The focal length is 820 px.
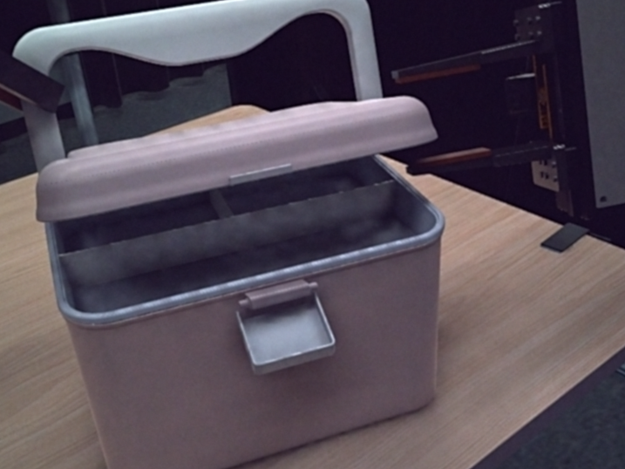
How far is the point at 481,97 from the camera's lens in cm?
193.1

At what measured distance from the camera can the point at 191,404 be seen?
1.471 feet

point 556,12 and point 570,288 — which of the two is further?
point 570,288

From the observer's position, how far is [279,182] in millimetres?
576

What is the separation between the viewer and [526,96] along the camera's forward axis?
1.635 ft

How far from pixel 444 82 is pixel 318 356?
1.67 metres

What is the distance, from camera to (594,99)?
17.86 inches

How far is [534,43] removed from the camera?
453 millimetres

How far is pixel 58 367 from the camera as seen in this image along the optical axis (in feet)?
1.91

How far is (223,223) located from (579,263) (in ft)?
1.02

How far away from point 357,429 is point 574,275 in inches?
9.35

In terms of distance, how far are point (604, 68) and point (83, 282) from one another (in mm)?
318

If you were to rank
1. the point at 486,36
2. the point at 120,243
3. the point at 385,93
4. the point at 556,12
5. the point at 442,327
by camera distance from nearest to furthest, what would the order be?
the point at 556,12
the point at 120,243
the point at 442,327
the point at 486,36
the point at 385,93

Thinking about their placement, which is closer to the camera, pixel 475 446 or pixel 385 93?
pixel 475 446

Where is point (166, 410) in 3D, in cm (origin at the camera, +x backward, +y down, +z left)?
(-44.4, 9.5, 7.9)

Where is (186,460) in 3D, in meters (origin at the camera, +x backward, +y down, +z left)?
(-0.466, 0.128, 0.071)

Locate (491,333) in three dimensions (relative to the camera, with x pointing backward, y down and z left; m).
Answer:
(-0.581, 0.070, -0.127)

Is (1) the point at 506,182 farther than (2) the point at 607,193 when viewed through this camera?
Yes

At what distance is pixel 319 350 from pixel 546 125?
19.8cm

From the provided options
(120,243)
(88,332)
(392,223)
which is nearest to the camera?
(88,332)

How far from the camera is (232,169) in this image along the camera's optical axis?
1.328ft

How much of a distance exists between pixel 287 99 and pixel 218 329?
1.60 m

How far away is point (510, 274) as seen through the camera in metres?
0.65
